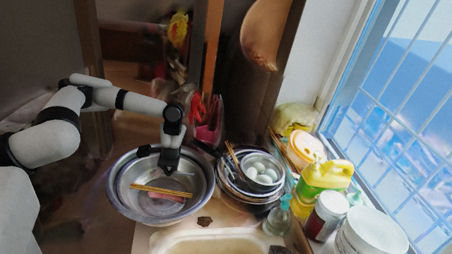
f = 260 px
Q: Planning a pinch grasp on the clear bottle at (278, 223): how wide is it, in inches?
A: 2.8 inches.
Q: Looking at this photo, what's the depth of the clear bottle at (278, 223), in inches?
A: 34.0 inches.
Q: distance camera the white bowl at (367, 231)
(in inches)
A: 30.8 inches.
